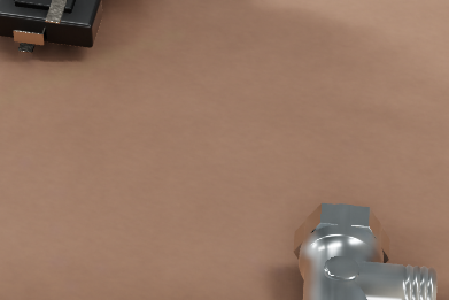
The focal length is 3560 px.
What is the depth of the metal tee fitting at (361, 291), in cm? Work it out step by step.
Actual size: about 3.8 cm
Opposite edges: (303, 295), (436, 287)
Apparent size = sqrt((436 - 303)^2 + (295 - 287)^2) = 133 px
Depth = focal length * actual size / apparent size = 3560 * 3.8 / 133 = 101.7 cm
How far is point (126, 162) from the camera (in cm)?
110.4
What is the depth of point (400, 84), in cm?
113.2
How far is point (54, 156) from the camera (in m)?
1.107
